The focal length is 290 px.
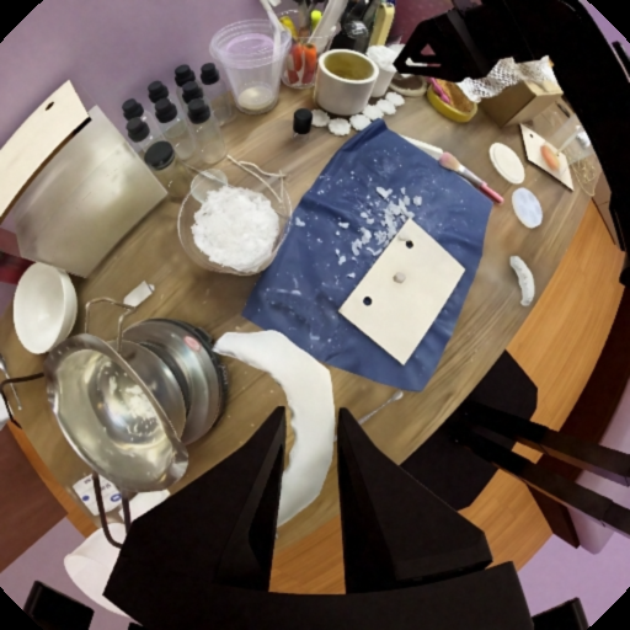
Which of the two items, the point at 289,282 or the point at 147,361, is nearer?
the point at 147,361

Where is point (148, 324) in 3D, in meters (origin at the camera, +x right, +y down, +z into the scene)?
(-0.166, 0.009, 0.252)

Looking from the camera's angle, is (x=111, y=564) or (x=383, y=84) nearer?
(x=111, y=564)

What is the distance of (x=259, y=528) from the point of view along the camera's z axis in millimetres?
75

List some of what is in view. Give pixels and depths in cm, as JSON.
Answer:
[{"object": "metal melting pot", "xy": [112, 399], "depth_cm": 21.1}, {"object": "long curved strip", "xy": [277, 352], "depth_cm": 10.7}, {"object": "navy blue sheet", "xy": [295, 309], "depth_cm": 31.5}, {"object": "cream board", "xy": [405, 320], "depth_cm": 32.2}, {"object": "cream round lid", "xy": [502, 163], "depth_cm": 35.8}, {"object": "white bowl", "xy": [54, 318], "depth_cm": 27.3}]

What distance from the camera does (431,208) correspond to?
0.340 meters

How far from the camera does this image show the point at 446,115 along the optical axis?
35.6 centimetres

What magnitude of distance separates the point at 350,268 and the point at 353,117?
22.4 cm

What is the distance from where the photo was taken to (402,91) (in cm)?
34.3

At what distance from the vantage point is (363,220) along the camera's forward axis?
32.6cm

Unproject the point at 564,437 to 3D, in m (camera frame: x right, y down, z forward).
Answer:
(0.578, 0.284, 0.443)

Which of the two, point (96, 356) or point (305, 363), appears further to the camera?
point (96, 356)

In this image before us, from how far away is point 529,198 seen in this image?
0.362 m

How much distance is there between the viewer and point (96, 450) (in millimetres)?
173

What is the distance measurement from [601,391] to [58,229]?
2.210 metres

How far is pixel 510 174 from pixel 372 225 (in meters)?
0.286

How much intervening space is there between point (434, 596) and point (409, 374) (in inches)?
12.32

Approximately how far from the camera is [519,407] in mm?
877
